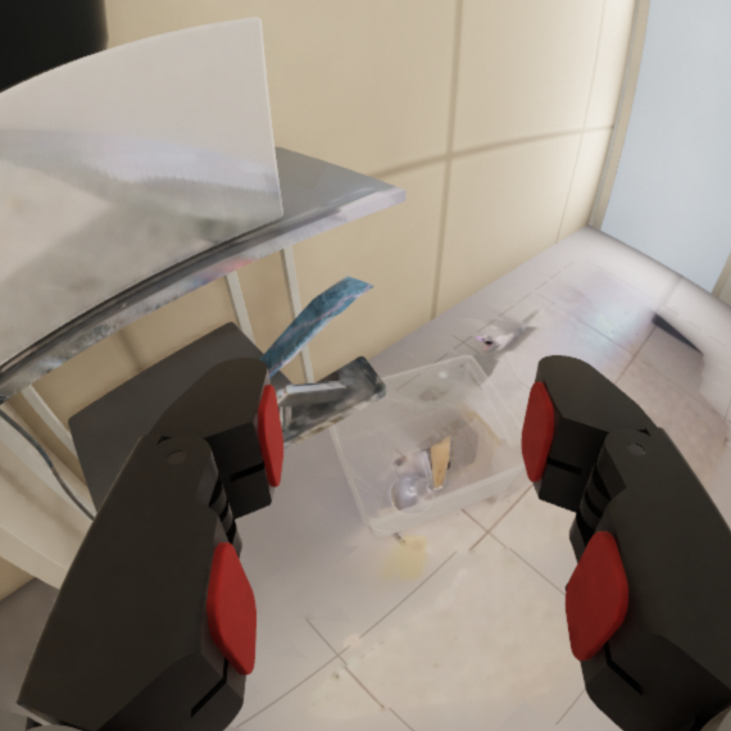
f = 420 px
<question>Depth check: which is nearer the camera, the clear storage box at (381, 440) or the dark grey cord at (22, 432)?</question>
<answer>dark grey cord</answer>
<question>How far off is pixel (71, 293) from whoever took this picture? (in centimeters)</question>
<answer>39.6</answer>
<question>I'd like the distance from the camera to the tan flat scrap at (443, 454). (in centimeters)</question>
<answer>124.7</answer>
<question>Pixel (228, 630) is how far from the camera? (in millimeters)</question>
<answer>75</answer>
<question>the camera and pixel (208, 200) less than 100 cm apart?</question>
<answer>yep</answer>
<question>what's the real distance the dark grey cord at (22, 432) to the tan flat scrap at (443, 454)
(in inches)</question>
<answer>43.5</answer>
